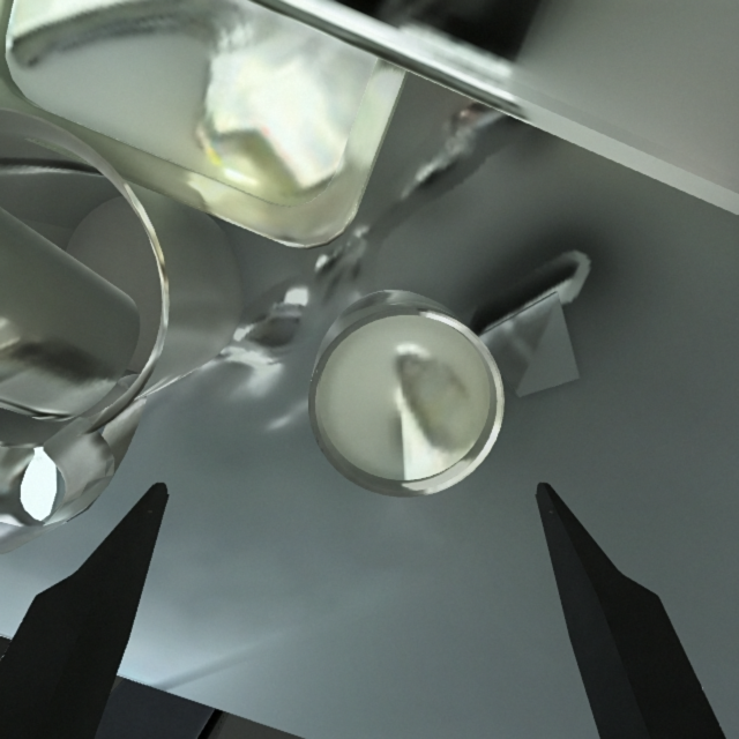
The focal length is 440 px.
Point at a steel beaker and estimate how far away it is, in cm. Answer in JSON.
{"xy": [409, 383], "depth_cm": 20.1}
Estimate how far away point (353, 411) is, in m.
0.203
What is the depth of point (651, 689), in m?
0.077
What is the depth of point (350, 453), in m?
0.207
